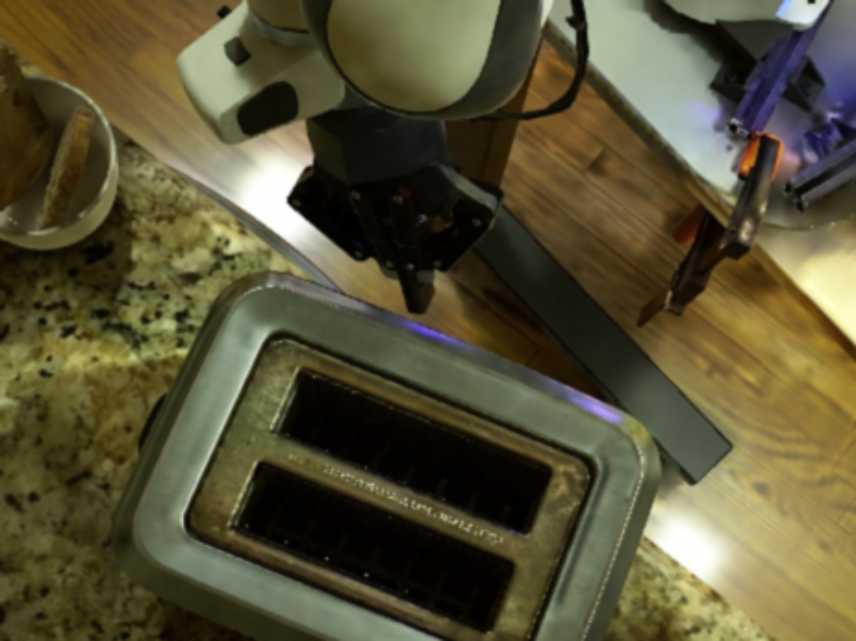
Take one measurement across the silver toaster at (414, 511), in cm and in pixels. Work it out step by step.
True size ≈ 26.2 cm
Endpoints: (153, 407), (620, 594)
Apparent size = √((620 - 153)² + (594 - 407)²) = 503 px
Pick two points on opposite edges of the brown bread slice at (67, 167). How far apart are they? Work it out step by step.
True size ≈ 7.9 cm
Endpoints: (46, 229), (87, 109)
Apparent size = √((87 - 46)² + (229 - 109)²) = 127 px
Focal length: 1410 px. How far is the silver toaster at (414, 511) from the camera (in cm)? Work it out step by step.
Distance from the camera = focal length × true size / apparent size = 1410 × 26.2 / 503 = 73.4 cm
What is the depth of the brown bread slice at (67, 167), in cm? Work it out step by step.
Distance from the camera = focal length × true size / apparent size = 1410 × 7.9 / 127 = 87.7 cm
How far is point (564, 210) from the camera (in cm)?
195.4
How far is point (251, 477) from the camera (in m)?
0.739
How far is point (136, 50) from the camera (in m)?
1.921
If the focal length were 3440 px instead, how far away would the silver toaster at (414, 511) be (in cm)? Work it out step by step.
Distance from the camera = focal length × true size / apparent size = 3440 × 26.2 / 503 = 179.2 cm
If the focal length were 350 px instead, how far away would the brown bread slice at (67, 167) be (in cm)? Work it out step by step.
Distance from the camera = focal length × true size / apparent size = 350 × 7.9 / 127 = 21.8 cm
